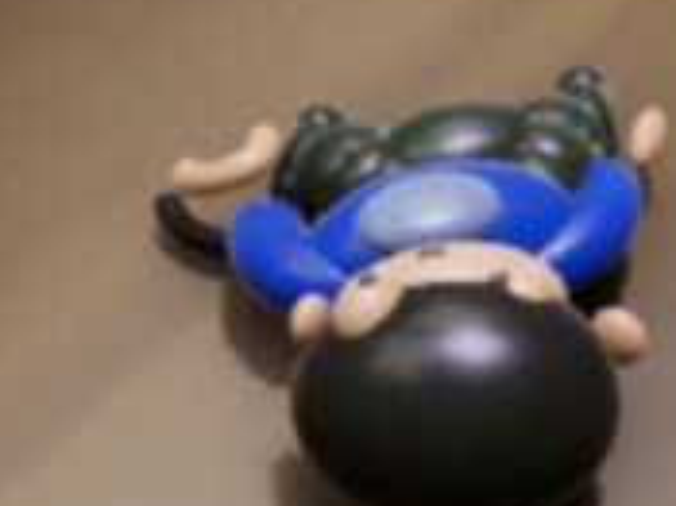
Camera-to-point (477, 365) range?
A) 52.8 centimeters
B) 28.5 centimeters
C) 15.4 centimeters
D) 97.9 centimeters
B
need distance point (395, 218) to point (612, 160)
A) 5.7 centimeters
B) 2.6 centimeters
B
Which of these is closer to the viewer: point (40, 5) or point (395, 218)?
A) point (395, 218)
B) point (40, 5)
A
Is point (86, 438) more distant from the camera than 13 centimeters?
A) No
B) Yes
B
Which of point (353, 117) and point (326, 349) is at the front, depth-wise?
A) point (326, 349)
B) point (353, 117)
A
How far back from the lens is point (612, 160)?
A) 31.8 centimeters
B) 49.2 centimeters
A
